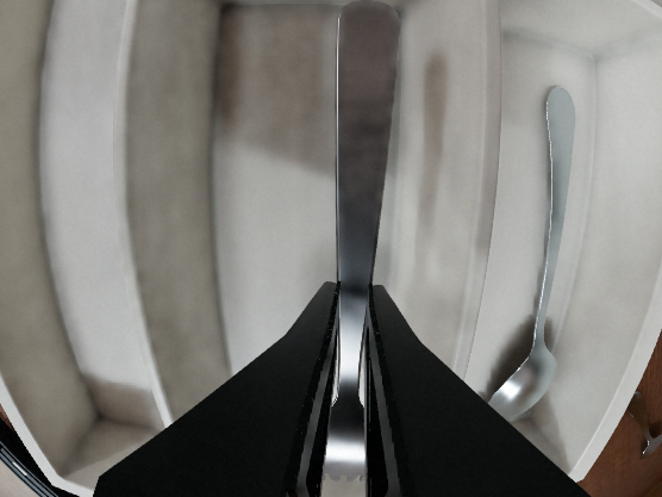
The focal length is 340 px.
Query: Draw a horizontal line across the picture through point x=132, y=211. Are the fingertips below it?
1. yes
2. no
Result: 1. yes
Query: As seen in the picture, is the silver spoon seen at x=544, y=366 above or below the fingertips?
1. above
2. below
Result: 2. below
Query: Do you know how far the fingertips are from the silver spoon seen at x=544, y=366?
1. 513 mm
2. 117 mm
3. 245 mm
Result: 2. 117 mm
